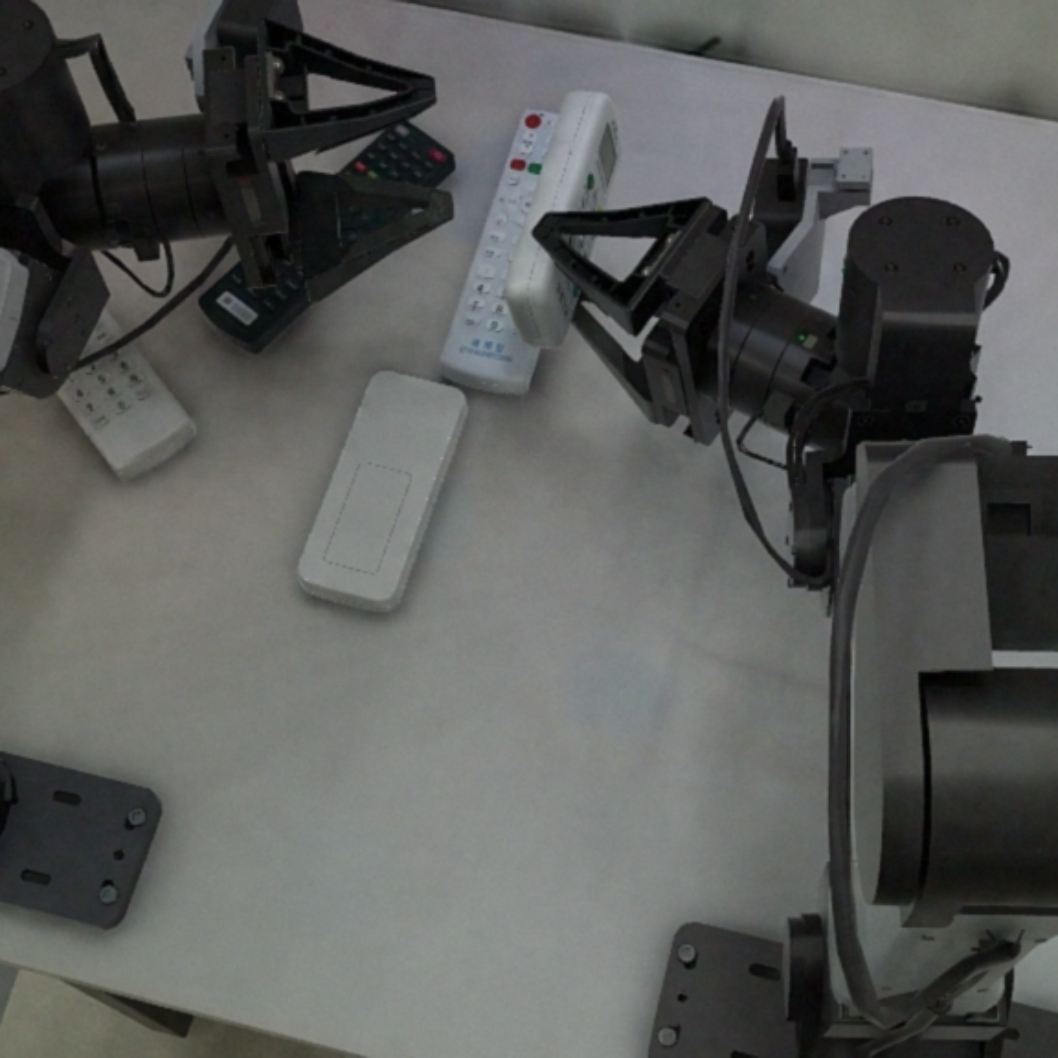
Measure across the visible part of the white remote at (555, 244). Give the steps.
Actual size ≈ 12.8 cm
Endpoints: (525, 343), (602, 92)
Apparent size = √((602 - 525)² + (343 - 92)²) = 263 px
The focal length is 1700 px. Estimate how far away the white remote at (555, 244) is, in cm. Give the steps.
Distance from the camera = focal length × actual size / apparent size = 1700 × 12.8 / 263 = 82.7 cm
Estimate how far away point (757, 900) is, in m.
0.816
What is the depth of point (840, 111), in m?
1.008
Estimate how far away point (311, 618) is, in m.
0.883
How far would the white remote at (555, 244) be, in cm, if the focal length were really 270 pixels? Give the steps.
Distance from the camera = focal length × actual size / apparent size = 270 × 12.8 / 263 = 13.1 cm
